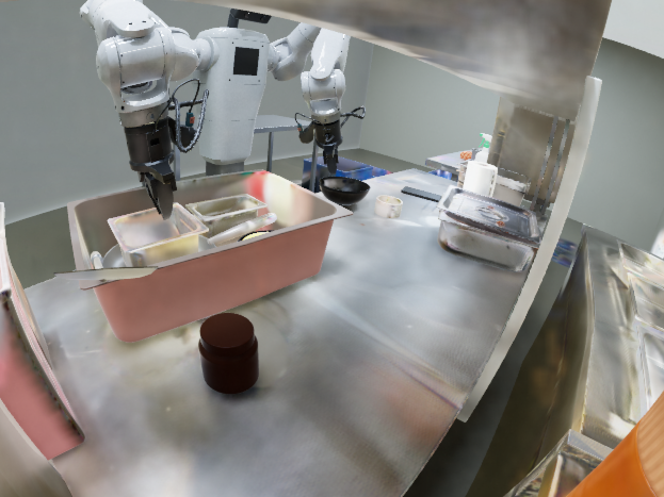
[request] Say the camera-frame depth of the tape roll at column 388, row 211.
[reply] About 110.0 cm
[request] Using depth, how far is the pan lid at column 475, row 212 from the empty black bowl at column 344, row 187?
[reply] About 47.5 cm
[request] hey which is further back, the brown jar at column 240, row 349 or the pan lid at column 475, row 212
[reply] The pan lid
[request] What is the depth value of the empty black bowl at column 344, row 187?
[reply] About 122.8 cm
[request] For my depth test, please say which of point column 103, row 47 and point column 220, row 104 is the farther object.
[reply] Point column 220, row 104
